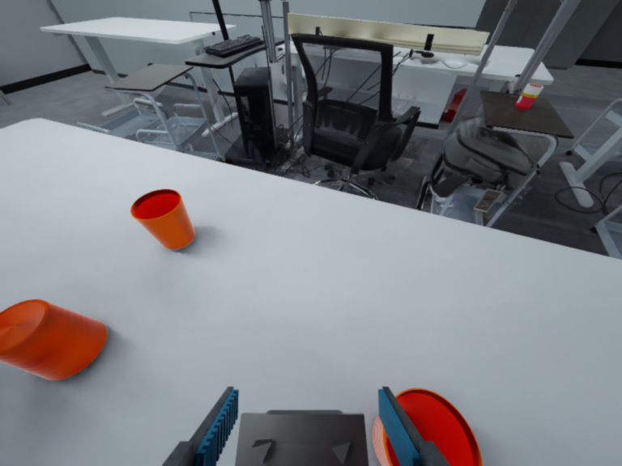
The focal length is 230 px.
[INFO] jaws-to-orange cup at (157, 213) translation: 24.9 cm to the left / 15.8 cm up / 22.1 cm forward.
[INFO] left-right and up-down from the gripper's centerline to the point at (151, 277): 23.7 cm to the left / 5.7 cm up.
[INFO] TCP to the point at (383, 235) along tool axis: 25.0 cm.
[INFO] Image up/down needed from the tool axis for the point at (168, 408): Down.
[INFO] the point at (151, 277) forward separation from the jaw tips along the tool axis: 20.0 cm.
[INFO] gripper-frame vertical shift to the point at (383, 235): 12.6 cm up.
[INFO] the point at (383, 235) lateral displacement from the jaws: 12.8 cm to the right.
